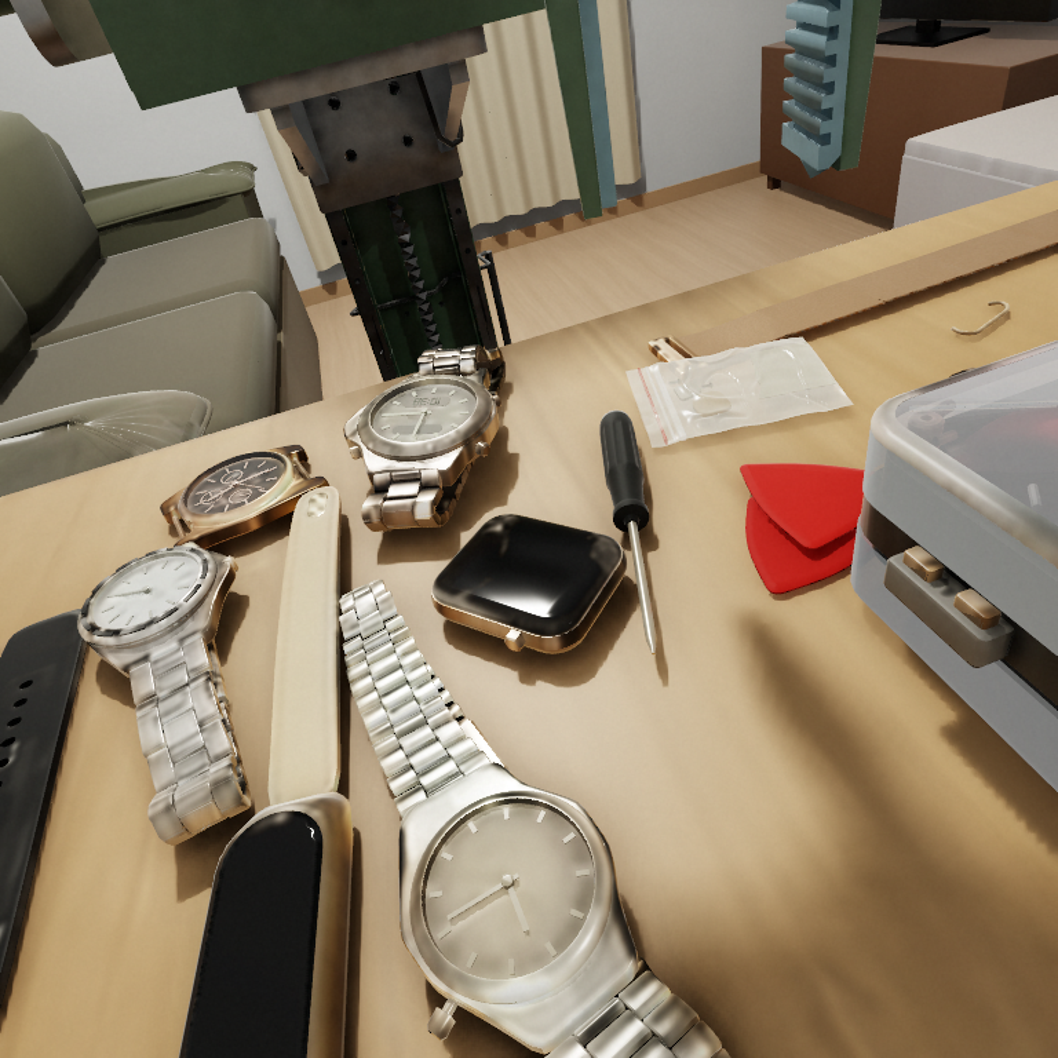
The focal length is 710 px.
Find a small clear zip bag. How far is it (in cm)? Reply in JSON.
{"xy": [693, 394], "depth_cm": 21.8}
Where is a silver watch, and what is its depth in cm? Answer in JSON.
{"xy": [502, 854], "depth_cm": 11.1}
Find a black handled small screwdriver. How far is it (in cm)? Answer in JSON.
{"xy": [613, 453], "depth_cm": 19.5}
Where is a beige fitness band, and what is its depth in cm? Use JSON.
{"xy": [280, 929], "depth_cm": 10.9}
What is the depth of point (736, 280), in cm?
29.4
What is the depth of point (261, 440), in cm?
26.4
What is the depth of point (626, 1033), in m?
0.091
